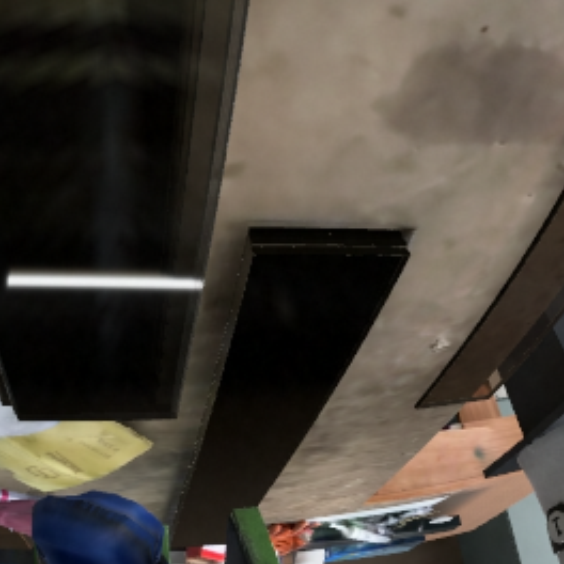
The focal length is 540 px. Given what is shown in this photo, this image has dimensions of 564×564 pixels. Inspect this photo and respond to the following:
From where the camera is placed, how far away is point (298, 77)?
0.700 ft

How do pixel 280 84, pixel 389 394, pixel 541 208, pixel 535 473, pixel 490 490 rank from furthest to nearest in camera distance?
1. pixel 490 490
2. pixel 535 473
3. pixel 389 394
4. pixel 541 208
5. pixel 280 84

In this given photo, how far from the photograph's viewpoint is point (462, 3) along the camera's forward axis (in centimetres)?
20.1

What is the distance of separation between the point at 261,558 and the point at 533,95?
9.60 inches

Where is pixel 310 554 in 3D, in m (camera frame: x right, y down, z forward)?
(0.109, 0.699, 1.282)

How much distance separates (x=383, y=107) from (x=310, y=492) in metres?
0.518

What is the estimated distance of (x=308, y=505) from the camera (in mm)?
675

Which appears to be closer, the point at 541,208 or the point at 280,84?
the point at 280,84

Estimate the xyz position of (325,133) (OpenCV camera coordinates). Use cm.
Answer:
(2.2, -6.7, 23.8)

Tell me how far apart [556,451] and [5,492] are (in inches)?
25.58

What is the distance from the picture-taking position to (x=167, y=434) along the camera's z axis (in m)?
0.433

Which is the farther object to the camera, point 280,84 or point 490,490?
point 490,490

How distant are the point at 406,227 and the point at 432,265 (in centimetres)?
4.5

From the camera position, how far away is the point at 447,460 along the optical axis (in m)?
1.267

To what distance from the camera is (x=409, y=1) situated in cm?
19.6

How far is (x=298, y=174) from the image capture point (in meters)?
0.253

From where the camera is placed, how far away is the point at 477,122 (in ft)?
0.826

